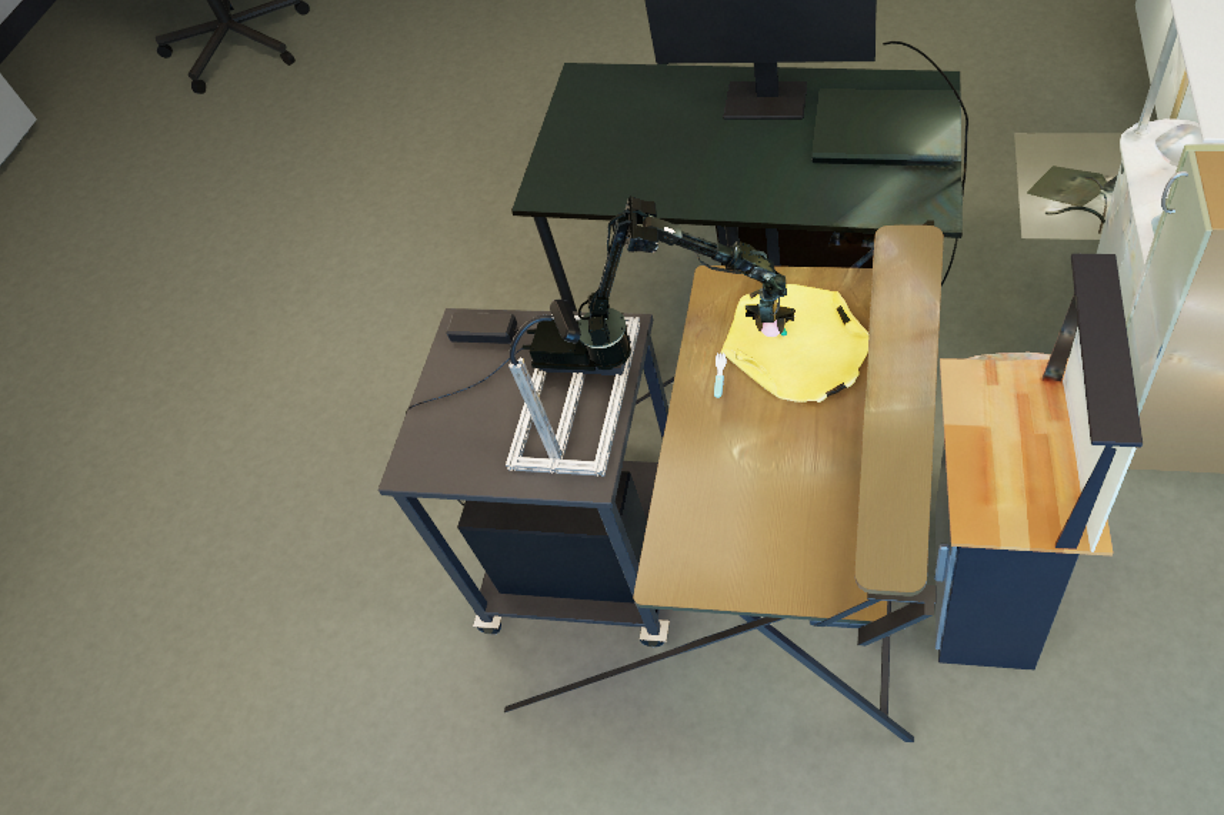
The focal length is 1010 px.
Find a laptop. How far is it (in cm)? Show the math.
Location: (867, 137)
Edge pixels: (815, 126), (960, 128)
Apparent size = sqrt((960 - 815)^2 + (128 - 126)^2) = 145 px
Real size ≈ 36.3 cm
Distance = focal length * real size / apparent size = 1010 * 36.3 / 145 = 252.8 cm
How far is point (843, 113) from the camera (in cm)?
260.8
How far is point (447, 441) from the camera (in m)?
2.026
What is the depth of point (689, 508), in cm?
188.8
